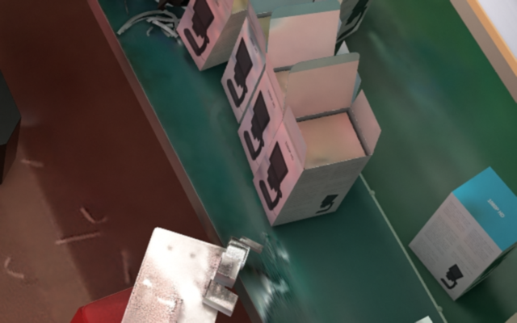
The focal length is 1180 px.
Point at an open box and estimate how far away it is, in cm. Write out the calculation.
Pixel: (310, 148)
Opposite edges: (278, 127), (369, 158)
Apparent size = √((369 - 278)² + (158 - 127)²) = 96 px
Real size ≈ 18.1 cm
Distance = focal length · real size / apparent size = 1180 · 18.1 / 96 = 222.5 cm
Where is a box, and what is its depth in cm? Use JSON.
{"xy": [472, 228], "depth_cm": 221.1}
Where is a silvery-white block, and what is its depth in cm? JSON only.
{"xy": [196, 291], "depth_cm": 221.3}
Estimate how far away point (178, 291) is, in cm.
220.5
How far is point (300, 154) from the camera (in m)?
2.15
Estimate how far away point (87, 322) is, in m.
2.45
